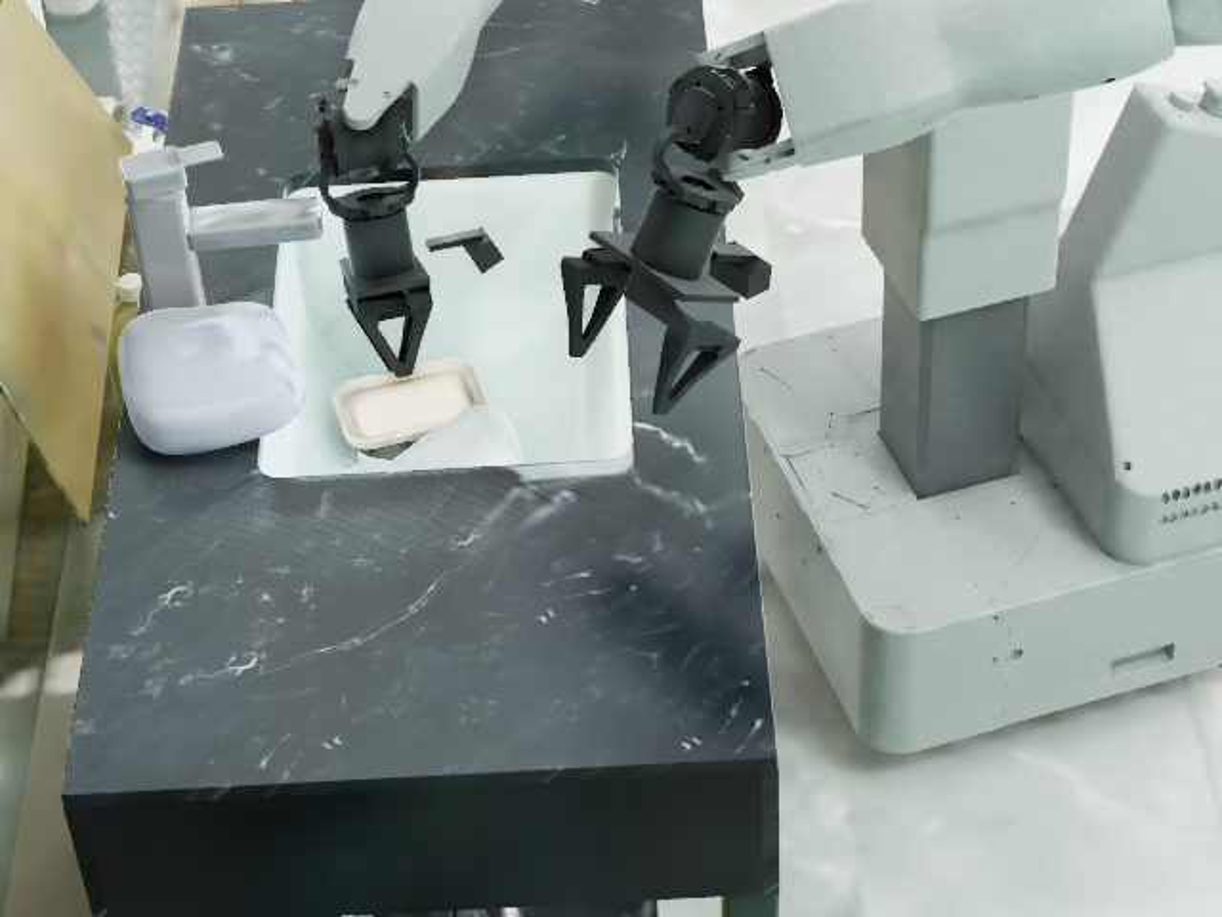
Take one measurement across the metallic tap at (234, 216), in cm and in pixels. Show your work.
Real span ~ 15.6 cm
Edge pixels: (132, 237), (320, 199)
Span in pixels = sqrt((320 - 132)**2 + (237 - 199)**2) = 192 px
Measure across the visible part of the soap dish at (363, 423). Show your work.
Real span ~ 12.9 cm
Edge pixels: (338, 419), (481, 386)
Span in pixels = sqrt((481 - 338)**2 + (419 - 386)**2) = 147 px
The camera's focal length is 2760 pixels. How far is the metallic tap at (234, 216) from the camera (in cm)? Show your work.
Distance = focal length * real span / span in pixels = 2760 * 15.6 / 192 = 224.2 cm
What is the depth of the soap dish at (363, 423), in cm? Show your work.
Distance = focal length * real span / span in pixels = 2760 * 12.9 / 147 = 242.2 cm
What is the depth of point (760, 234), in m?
3.813
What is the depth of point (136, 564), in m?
2.112
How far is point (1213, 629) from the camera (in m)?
3.031
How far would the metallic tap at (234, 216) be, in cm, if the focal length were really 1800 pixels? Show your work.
Distance = focal length * real span / span in pixels = 1800 * 15.6 / 192 = 146.2 cm
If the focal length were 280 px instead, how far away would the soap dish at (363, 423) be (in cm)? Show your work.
Distance = focal length * real span / span in pixels = 280 * 12.9 / 147 = 24.6 cm
